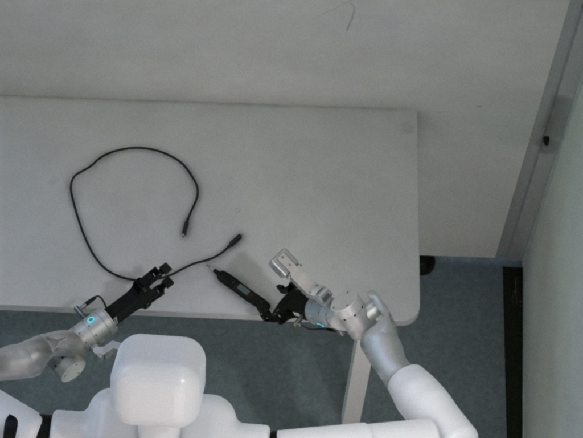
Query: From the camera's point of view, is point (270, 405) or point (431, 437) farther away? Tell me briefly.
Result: Point (270, 405), I'd say.
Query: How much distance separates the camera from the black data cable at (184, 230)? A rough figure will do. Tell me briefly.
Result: 4.4 m or so.
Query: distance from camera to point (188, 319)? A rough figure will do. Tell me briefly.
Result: I'd say 5.2 m.
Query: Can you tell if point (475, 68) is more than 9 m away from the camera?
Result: nope
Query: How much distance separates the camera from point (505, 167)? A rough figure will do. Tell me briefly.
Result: Maybe 4.8 m.
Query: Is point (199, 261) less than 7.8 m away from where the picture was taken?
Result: yep
